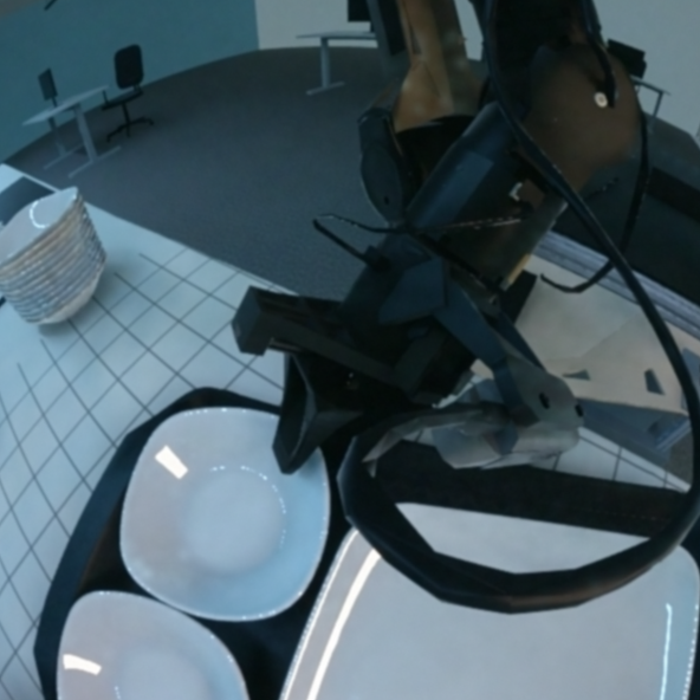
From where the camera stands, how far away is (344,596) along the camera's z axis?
0.168m

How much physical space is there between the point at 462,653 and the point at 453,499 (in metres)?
0.096

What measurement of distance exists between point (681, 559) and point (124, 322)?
1.637 ft

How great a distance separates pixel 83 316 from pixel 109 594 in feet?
1.012

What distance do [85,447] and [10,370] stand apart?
7.49 inches

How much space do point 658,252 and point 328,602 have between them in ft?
2.146

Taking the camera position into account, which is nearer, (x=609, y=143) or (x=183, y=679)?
(x=609, y=143)

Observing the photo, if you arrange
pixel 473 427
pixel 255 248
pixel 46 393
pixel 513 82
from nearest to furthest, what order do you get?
pixel 473 427 < pixel 513 82 < pixel 46 393 < pixel 255 248

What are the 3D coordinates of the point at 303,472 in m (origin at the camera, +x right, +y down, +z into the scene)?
(-0.028, 0.071, 0.210)

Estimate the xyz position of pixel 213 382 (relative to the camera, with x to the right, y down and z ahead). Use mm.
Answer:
(-109, 25, 285)

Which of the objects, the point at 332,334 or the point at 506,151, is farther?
the point at 332,334

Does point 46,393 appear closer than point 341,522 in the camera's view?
No

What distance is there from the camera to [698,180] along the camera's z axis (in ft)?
1.769

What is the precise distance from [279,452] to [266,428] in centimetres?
2.9

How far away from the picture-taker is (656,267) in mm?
426

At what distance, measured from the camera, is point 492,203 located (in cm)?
12.6

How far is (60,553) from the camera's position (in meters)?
0.194

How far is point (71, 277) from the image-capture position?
31.1 centimetres

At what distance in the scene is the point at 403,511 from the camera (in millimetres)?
186

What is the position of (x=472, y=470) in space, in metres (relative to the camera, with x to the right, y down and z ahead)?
(0.075, 0.075, 0.217)

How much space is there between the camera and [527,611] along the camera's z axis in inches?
1.09

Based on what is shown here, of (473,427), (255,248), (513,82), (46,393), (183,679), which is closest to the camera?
(473,427)

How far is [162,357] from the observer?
1.000ft
